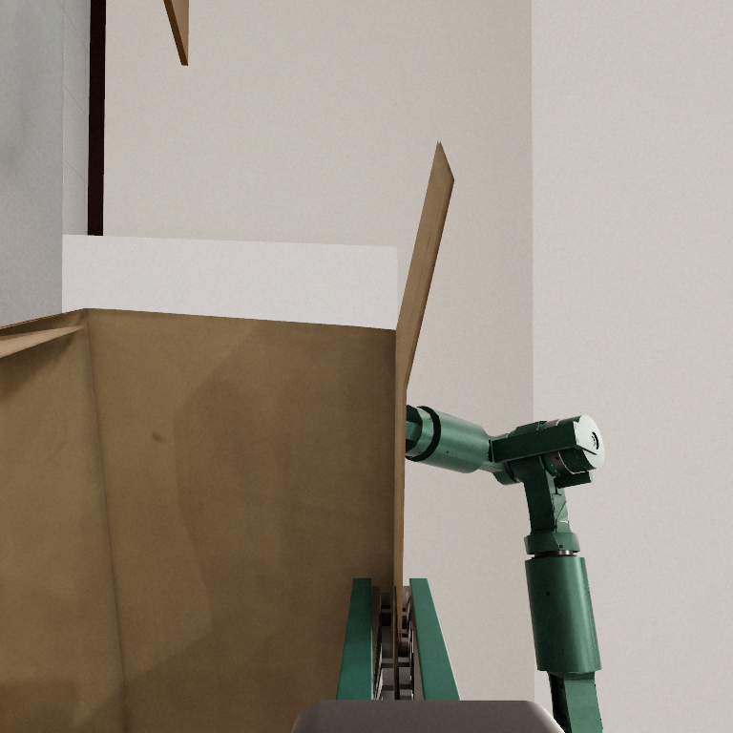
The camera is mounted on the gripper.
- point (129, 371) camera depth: 6.6 inches
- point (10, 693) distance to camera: 7.5 inches
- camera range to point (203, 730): 7.4 inches
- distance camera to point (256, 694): 6.9 inches
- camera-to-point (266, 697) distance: 6.9 inches
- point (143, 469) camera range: 6.8 inches
